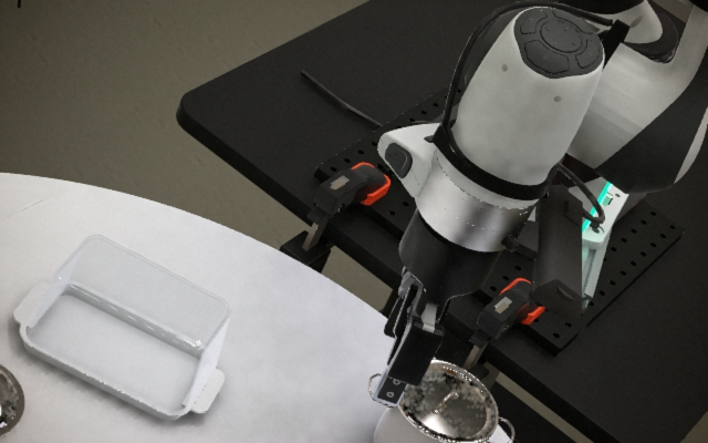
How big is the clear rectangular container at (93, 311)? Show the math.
True size ~ 15.8 cm
Edges: (49, 280), (215, 368)
Size in the image = sqrt((215 - 49)**2 + (368 - 280)**2) = 188 px
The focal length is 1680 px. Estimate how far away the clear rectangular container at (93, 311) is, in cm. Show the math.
Depth = focal length * true size / size in the image = 1680 * 15.8 / 188 = 141.2 cm
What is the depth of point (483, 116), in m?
1.221
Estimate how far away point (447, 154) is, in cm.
125.8
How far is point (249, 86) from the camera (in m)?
1.771
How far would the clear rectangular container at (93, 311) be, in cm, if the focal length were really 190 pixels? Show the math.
Depth = focal length * true size / size in the image = 190 * 15.8 / 188 = 16.0 cm
